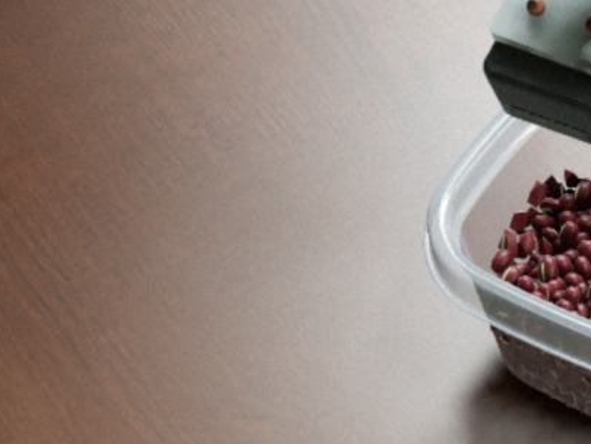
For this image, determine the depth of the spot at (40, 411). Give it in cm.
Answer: 81.4 cm.
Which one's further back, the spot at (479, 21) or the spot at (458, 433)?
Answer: The spot at (479, 21).
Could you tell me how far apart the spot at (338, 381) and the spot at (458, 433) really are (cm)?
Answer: 5.2 cm.
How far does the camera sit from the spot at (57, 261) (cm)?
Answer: 86.6 cm.
